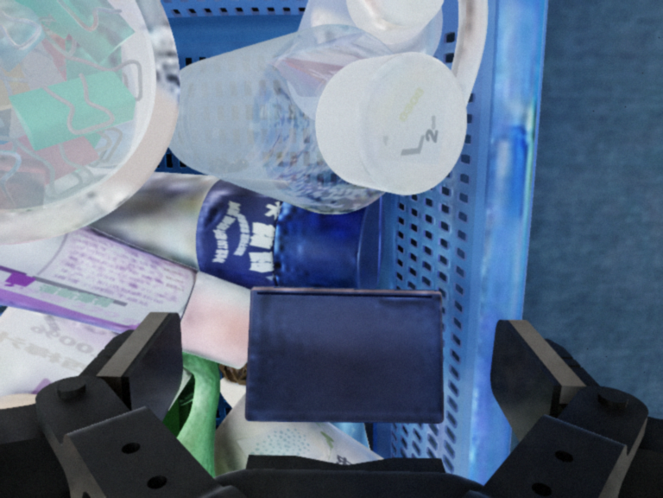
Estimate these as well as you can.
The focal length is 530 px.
Query: is the point at (79, 494) more distant from the lens than the dark blue box @ (315, 353)
Result: no
Query: is the point at (307, 375) more distant from the lens than the point at (388, 248)
Result: no
Query: is the point at (547, 261) more distant from the lens than the point at (460, 186)
Result: yes
Query: is the point at (549, 384) more distant from the lens than the point at (1, 348)
Result: no
Query: I want to know how far the dark blue box @ (315, 353) is from the point at (460, 186). In mm, please.
Result: 103 mm
Query: Give an estimate of the distance between the point at (79, 494) and the point at (547, 261). In mm, please.
Result: 280 mm
